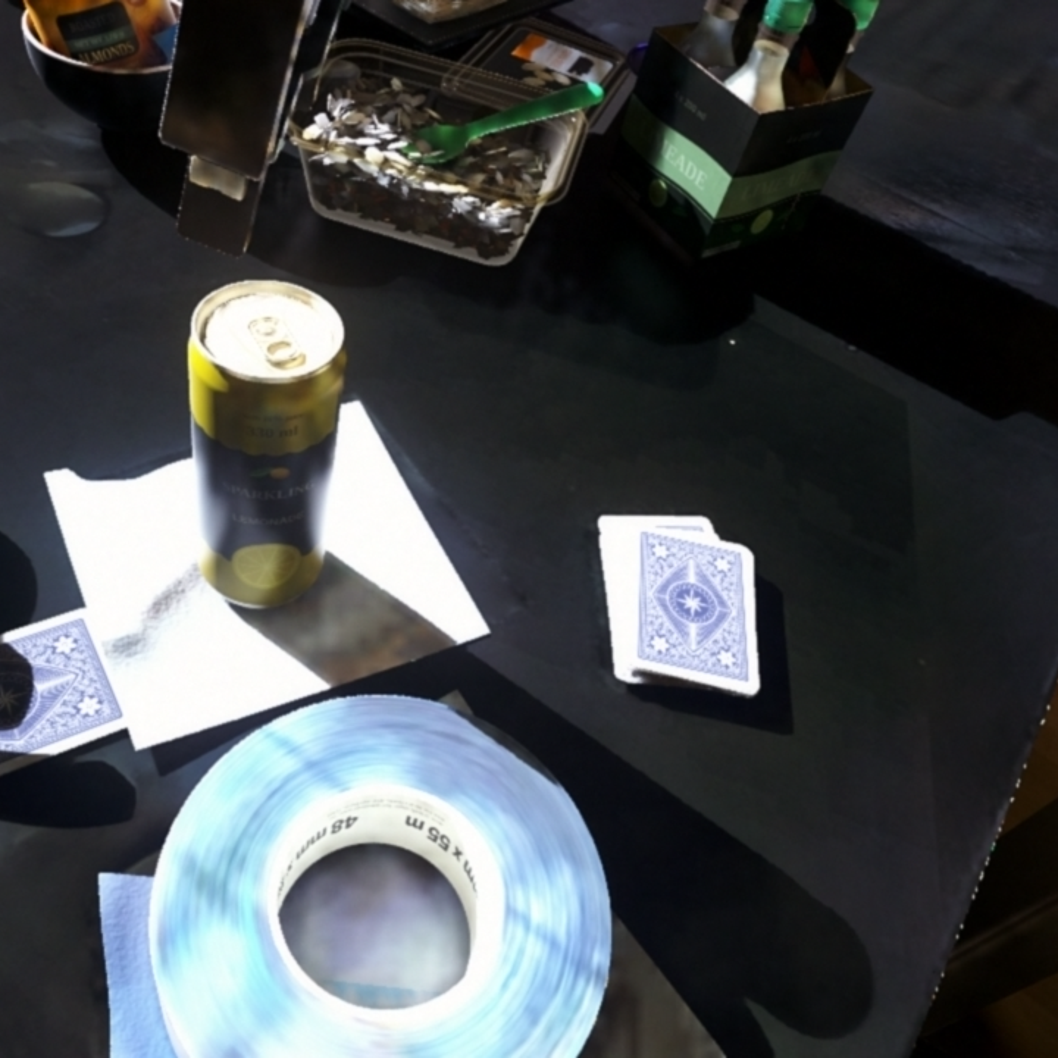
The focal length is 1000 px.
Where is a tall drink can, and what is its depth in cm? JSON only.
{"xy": [254, 348], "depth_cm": 35.6}
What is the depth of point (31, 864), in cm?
36.8
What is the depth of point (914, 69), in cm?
98.4
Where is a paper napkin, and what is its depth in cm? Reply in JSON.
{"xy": [146, 563], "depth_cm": 45.5}
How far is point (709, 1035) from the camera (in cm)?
35.7
